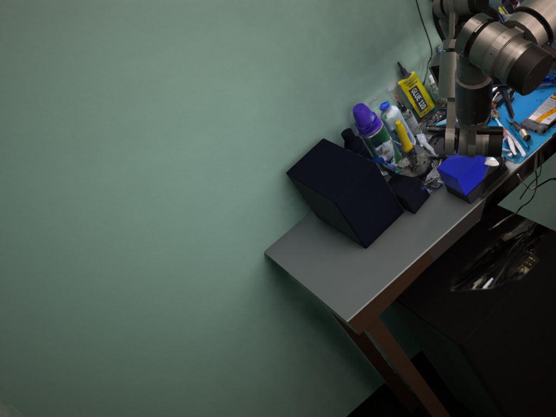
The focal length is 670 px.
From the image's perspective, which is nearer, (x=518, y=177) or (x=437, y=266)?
(x=518, y=177)

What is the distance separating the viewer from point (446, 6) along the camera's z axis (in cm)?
133.3

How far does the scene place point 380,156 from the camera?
179.4 centimetres

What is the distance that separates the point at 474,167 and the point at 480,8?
389 mm

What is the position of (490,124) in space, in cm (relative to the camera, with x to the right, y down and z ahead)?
(55.2, -21.8, 174.2)

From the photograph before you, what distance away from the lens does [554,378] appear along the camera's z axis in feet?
5.876

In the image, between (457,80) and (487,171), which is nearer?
(457,80)

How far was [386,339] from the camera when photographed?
157.5cm

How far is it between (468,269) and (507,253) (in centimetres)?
10.3

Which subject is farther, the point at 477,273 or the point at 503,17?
the point at 503,17

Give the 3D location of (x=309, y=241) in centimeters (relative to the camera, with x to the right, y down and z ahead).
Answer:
(8.4, 8.8, 179.8)

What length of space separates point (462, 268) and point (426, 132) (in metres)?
0.405

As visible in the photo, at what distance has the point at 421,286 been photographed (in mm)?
1717

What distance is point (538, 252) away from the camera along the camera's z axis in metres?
1.604

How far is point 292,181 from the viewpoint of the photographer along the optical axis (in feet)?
5.767

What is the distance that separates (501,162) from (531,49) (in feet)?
1.999

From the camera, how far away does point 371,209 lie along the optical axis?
1.628m
